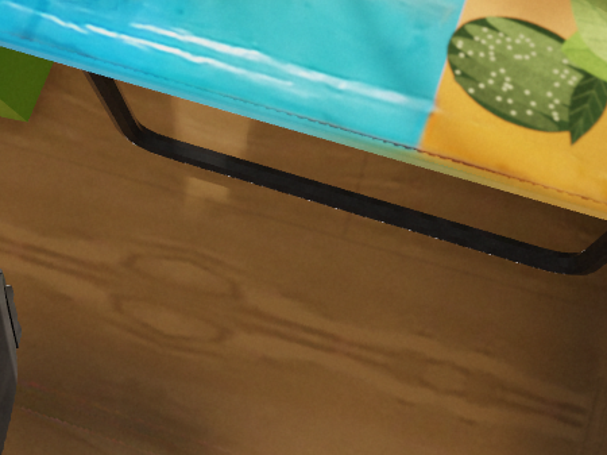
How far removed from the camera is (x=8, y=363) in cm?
10.3

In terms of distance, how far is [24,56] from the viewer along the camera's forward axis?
1.851 feet

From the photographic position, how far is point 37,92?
599 millimetres

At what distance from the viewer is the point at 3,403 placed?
0.101 metres

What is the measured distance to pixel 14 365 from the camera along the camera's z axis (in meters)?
0.106

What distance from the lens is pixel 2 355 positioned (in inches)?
3.96

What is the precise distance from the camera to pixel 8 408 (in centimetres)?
10.3
